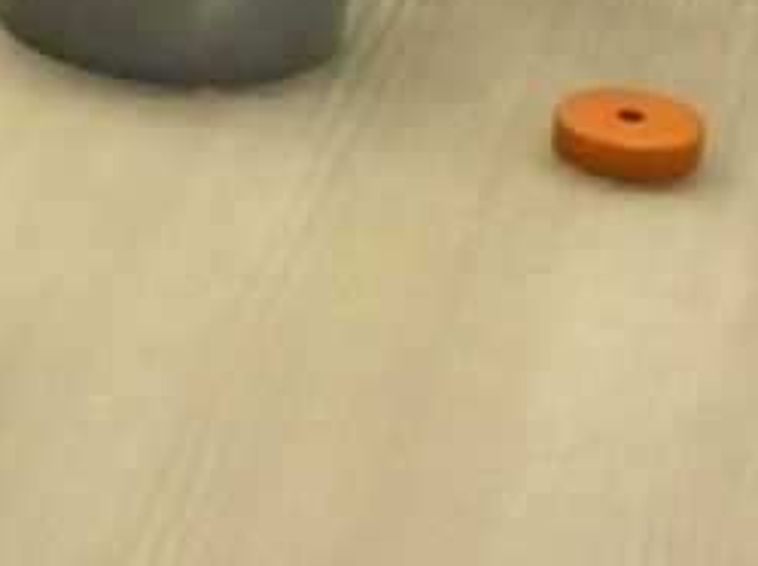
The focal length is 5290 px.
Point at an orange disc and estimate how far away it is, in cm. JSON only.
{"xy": [631, 147], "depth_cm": 127.7}
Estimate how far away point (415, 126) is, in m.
1.302
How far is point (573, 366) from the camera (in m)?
1.181
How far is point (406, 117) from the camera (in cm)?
130.7
